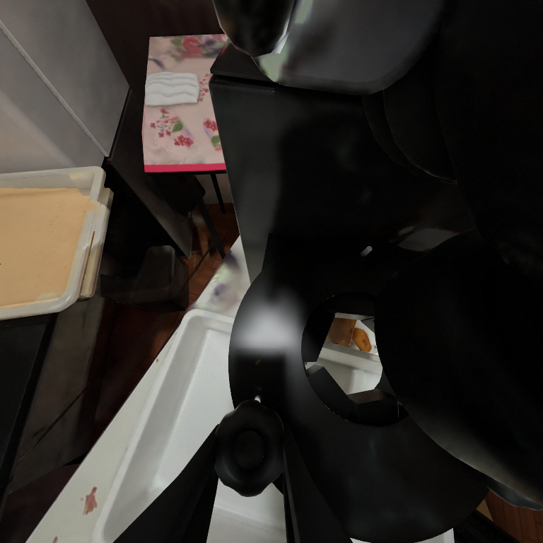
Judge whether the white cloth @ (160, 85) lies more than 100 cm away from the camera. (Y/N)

N

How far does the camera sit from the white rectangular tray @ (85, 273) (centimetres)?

Approximately 39.5 cm

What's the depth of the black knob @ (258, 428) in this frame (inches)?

Approximately 3.7 in

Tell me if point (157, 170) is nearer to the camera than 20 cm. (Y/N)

N

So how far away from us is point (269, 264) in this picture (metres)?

Approximately 0.169 m

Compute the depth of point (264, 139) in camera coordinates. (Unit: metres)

Approximately 0.127 m

